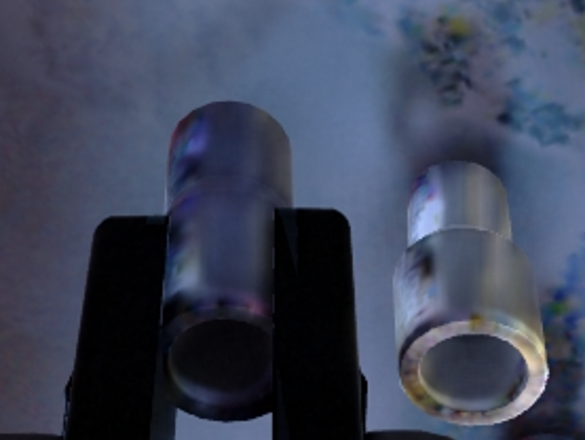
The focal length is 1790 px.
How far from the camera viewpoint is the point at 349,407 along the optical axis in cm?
13.6

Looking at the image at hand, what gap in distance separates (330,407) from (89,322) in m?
0.02

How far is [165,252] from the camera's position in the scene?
15.2 centimetres

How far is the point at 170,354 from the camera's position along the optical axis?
0.491 ft

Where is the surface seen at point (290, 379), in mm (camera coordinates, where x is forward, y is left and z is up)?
(137, 0, -12)

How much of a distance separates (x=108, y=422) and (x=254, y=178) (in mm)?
34

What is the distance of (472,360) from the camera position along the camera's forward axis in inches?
7.99

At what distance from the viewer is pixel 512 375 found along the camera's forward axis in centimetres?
19.8

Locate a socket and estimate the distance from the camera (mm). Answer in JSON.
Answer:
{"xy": [212, 381], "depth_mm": 153}

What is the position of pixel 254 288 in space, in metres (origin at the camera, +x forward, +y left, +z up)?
(0.147, 0.003, -0.006)

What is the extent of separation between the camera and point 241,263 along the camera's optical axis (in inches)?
5.86

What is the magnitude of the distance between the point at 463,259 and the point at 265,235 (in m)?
0.05

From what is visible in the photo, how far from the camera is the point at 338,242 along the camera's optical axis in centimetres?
15.2

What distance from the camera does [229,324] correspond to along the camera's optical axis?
0.525 feet
